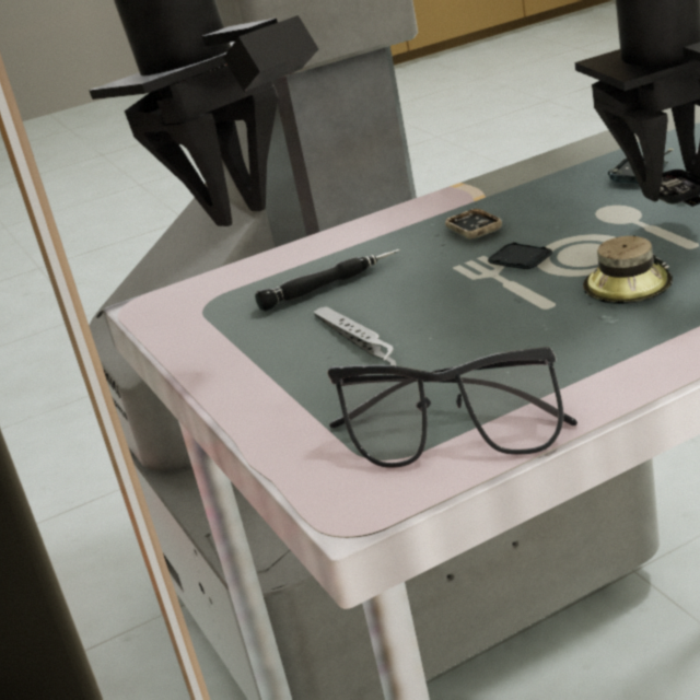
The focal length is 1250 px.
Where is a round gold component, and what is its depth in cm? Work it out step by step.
Pixel: (632, 282)
Edge pixels: (595, 270), (667, 270)
Span in the image = 667 − 595 = 72 px
Actual span ≈ 4.8 cm
Depth = focal length × actual span / span in the image = 1250 × 4.8 / 72 = 83.3 cm
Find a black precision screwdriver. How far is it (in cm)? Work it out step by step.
Pixel: (350, 267)
Edge pixels: (256, 302), (377, 261)
Span in the image = √((377 − 256)² + (302 − 261)²) = 128 px
Actual span ≈ 9.6 cm
Depth = focal length × actual span / span in the image = 1250 × 9.6 / 128 = 93.8 cm
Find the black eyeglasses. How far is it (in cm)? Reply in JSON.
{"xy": [515, 408], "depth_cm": 68.4}
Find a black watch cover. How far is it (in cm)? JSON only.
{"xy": [514, 257], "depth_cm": 89.8}
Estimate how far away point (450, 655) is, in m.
1.31
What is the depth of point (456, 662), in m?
1.32
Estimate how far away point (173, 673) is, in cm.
144.7
